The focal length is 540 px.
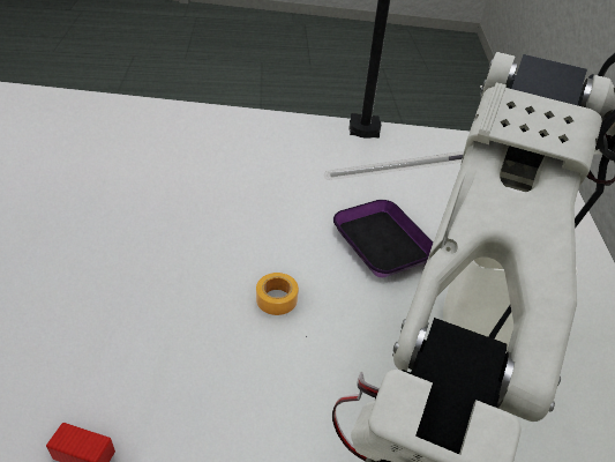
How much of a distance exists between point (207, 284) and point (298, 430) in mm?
183

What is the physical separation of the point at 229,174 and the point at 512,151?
49.4 cm

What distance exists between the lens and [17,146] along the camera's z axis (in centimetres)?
71.5

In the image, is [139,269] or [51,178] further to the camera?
[51,178]

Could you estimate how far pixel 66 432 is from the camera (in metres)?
0.41

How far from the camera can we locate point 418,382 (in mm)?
191

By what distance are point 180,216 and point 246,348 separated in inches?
8.00

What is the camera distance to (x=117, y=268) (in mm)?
562

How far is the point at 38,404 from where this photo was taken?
44.4cm

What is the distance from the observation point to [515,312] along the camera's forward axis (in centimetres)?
21.8

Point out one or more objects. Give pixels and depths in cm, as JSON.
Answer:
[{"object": "pen", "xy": [394, 165], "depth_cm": 44.3}, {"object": "orange tape roll", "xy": [261, 297], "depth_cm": 52.0}]

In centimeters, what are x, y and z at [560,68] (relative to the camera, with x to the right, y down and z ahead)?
(11.5, -7.4, 24.1)

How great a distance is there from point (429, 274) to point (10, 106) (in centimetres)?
76.6

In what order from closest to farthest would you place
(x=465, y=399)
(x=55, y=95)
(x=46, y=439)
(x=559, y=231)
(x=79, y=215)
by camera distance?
(x=465, y=399) → (x=559, y=231) → (x=46, y=439) → (x=79, y=215) → (x=55, y=95)

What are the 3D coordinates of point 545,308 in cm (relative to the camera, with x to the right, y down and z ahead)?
(9.1, 3.0, 20.2)

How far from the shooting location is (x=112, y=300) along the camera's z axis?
1.737 ft

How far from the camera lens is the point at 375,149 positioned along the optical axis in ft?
2.51

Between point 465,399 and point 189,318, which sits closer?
point 465,399
